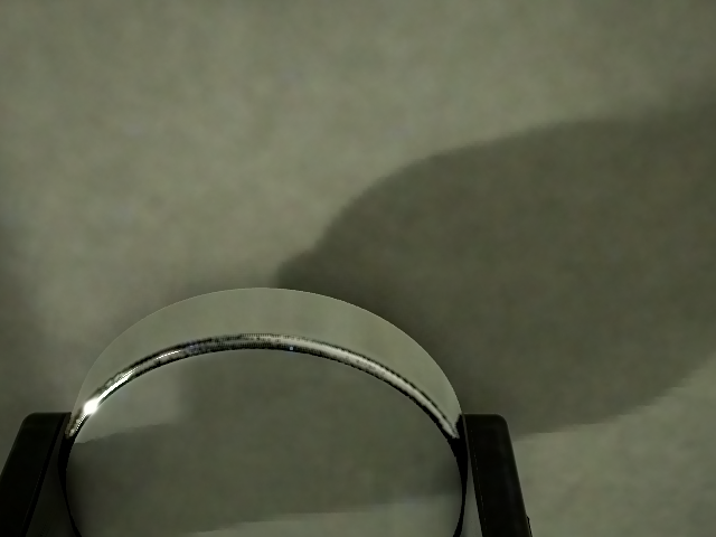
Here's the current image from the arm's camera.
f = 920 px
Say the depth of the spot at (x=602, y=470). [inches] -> ~7 inches
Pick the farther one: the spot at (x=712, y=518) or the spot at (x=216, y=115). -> the spot at (x=712, y=518)
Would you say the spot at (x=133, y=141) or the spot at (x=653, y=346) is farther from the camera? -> the spot at (x=653, y=346)
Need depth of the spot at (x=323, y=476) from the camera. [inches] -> ~5 inches
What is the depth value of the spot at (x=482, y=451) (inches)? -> ~5 inches
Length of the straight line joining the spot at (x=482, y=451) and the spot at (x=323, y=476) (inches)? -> ~1 inch
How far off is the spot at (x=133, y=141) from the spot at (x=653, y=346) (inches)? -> ~4 inches
